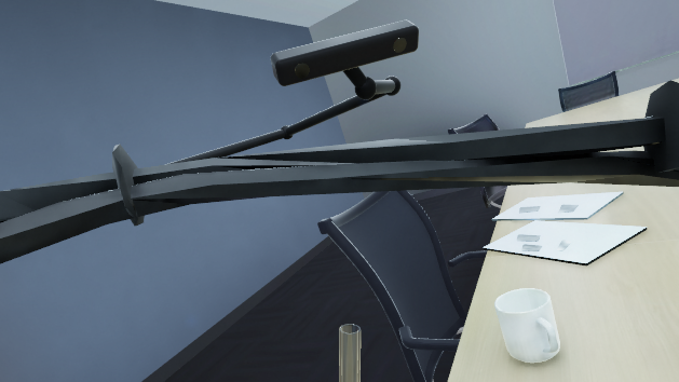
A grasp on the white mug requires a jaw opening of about 7.5 cm.
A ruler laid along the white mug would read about 11.3 cm.
